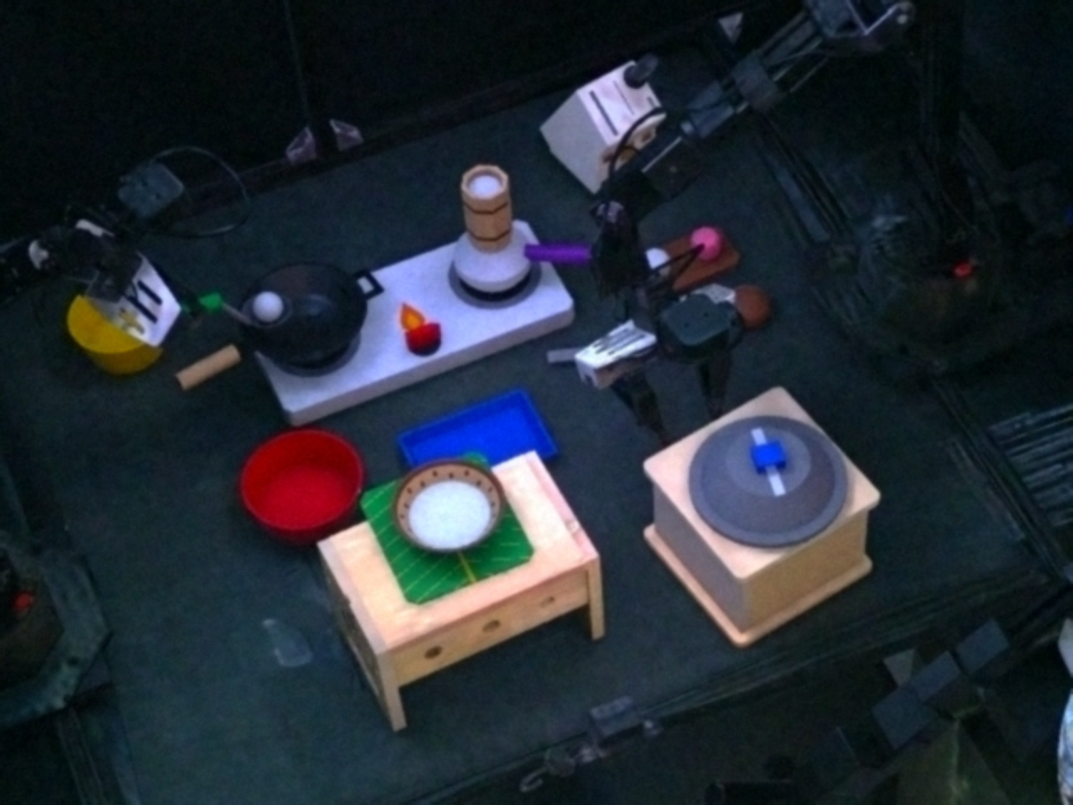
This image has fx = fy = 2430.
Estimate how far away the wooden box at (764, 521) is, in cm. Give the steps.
True size: about 18.5 cm
Edges: (707, 424), (814, 605)
Apparent size = sqrt((814 - 707)^2 + (605 - 424)^2) = 210 px
Depth = focal length * true size / apparent size = 2430 * 18.5 / 210 = 214.1 cm
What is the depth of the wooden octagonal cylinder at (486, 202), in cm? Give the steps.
True size: about 8.4 cm
Edges: (482, 166), (492, 251)
Apparent size = sqrt((492 - 482)^2 + (251 - 166)^2) = 86 px
Depth = focal length * true size / apparent size = 2430 * 8.4 / 86 = 237.3 cm
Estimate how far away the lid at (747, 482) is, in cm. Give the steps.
True size: about 13.6 cm
Edges: (689, 482), (847, 482)
Apparent size = 847 - 689 = 158 px
Depth = focal length * true size / apparent size = 2430 * 13.6 / 158 = 209.2 cm
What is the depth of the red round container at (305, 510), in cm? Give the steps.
True size: about 10.9 cm
Edges: (241, 488), (360, 488)
Apparent size = 360 - 241 = 119 px
Depth = focal length * true size / apparent size = 2430 * 10.9 / 119 = 222.6 cm
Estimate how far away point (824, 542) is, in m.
2.101
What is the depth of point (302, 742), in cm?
210.2
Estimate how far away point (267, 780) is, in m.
2.081
